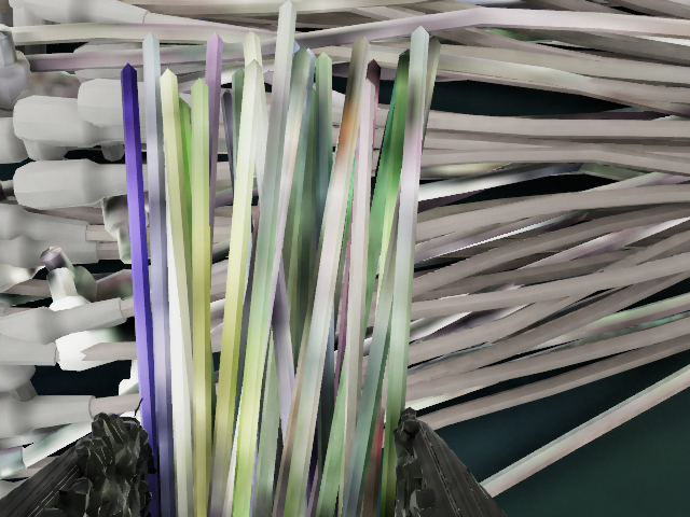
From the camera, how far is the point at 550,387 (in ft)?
0.550

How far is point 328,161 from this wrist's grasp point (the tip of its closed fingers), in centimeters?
4.0

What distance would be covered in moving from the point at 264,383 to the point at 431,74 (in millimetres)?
47

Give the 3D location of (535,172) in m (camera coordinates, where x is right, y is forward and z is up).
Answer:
(0.038, 0.164, 0.017)

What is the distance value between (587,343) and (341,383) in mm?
80

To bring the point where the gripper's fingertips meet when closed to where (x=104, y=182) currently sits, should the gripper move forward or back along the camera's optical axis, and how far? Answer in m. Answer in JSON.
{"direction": "forward", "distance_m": 0.042}

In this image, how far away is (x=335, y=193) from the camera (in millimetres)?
104

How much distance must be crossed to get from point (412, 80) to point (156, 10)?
0.080 metres

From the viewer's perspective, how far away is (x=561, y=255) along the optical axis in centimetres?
16.4

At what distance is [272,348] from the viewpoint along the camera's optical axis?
108mm

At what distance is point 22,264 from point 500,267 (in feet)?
0.311

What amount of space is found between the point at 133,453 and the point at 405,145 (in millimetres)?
51

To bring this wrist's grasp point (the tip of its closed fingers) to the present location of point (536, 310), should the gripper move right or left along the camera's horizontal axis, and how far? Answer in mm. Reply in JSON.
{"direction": "right", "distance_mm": 45}

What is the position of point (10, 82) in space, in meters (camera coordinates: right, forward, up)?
(-0.065, 0.160, 0.034)

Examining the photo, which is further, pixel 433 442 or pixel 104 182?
pixel 104 182

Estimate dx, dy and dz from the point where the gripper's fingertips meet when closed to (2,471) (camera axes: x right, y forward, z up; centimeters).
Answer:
(-5.3, 4.3, -1.3)

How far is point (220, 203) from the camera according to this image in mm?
168

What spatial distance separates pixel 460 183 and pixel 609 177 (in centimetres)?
3.0

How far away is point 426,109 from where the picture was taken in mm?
110

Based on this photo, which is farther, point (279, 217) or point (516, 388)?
point (516, 388)

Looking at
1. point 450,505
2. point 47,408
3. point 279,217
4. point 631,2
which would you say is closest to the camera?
point 450,505

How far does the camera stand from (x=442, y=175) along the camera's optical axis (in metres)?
0.169

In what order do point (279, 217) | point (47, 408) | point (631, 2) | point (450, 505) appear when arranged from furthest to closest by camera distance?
1. point (631, 2)
2. point (47, 408)
3. point (279, 217)
4. point (450, 505)

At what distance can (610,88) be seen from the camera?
0.525ft

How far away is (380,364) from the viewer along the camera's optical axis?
0.103 metres

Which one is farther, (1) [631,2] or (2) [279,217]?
(1) [631,2]

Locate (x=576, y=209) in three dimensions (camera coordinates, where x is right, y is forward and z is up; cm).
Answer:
(4.3, 15.5, 0.9)
